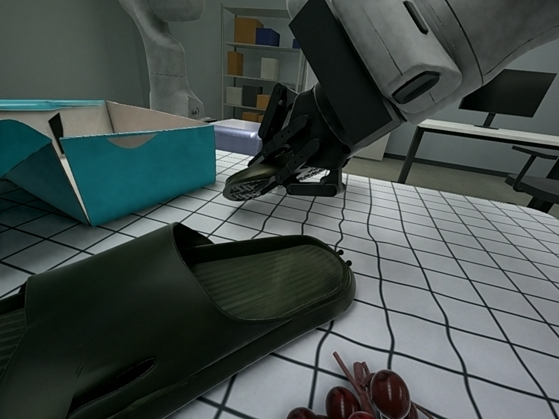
(1) how far away is the point at column 205, row 120 from the camera in this shot
Give it in cm. Roughly is fine. Digits only.
Solution: 87
(2) how far away is the shoe box at column 81, row 147 from the camera in this shot
Give it in cm. Roughly is fine. Digits only.
Solution: 23
(3) how far away is the point at column 488, row 373 from the camera in this shot
Give it in cm. Roughly is fine. Digits only.
Solution: 17
(4) how far away is the point at column 390, row 204 from the camera in this shot
Give it in cm. Roughly is fine. Digits only.
Solution: 42
(5) how far away is the point at column 12, row 177 from the camera in this shot
Give it in cm. Roughly is fine. Digits only.
Solution: 32
(6) how far away is the point at column 292, row 25 from the camera in this shot
Give it in cm. Roughly is fine. Digits only.
Solution: 15
(7) Depth reading at the point at column 153, row 176, in cm? Roughly is fine. Digits only.
Solution: 31
(8) What's the camera's distance to the point at column 203, row 186, in cm? Roughly is fine. Digits only.
Solution: 40
